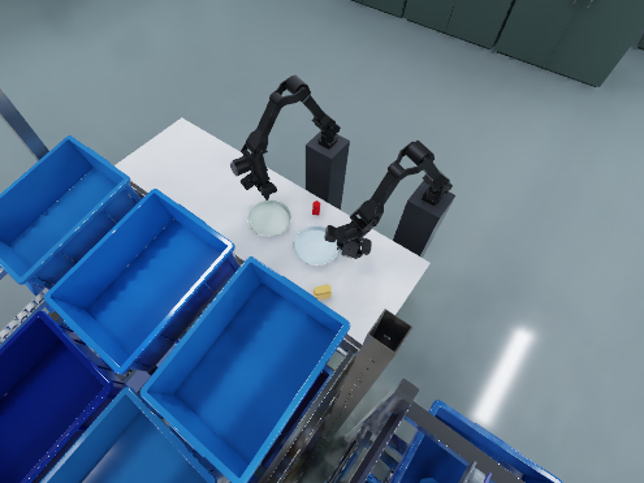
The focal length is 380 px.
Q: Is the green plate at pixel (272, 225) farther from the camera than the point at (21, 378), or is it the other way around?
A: The green plate at pixel (272, 225)
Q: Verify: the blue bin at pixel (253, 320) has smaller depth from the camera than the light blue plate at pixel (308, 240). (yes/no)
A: Yes
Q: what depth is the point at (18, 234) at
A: About 1.37 metres
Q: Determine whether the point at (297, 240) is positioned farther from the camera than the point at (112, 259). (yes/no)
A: Yes
